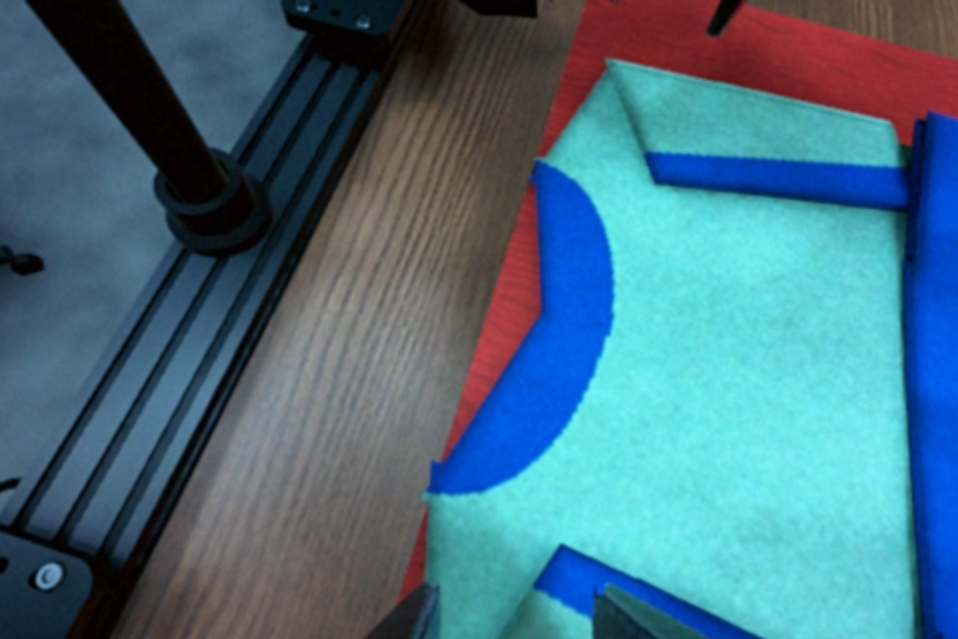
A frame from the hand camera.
If we only count the gripper's forward direction, how far is the spot at pixel (680, 118) from the fingertips? [cm] -> 11.9 cm.
Should you shift left or right to be lined up with the spot at pixel (444, 526)? -> Left.
Where does the spot at pixel (680, 118) sit, left or right, with respect to the gripper? -> Right.
For alignment with the spot at pixel (166, 513), what lateral step should the arm take? [cm] -> Left by 15.0 cm.
